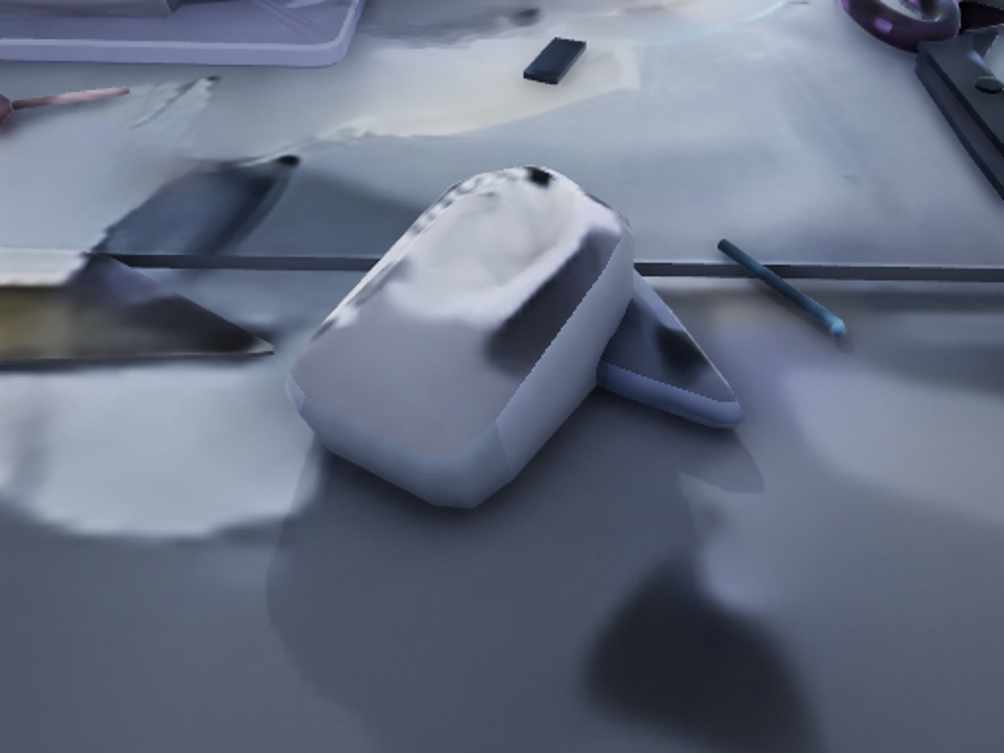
1. How wide is the rounded grey block located at 502,312 where the fingers would close on it, in cm?
7.4
2. wondering how long the rounded grey block located at 502,312 is
Give it in cm.
10.5
3. nearer the camera? the thin dark blue rod or the screwdriver located at 93,95
thin dark blue rod
4. the rounded grey block located at 502,312 vs the small dark rectangular block located at 552,73, which is further away
small dark rectangular block
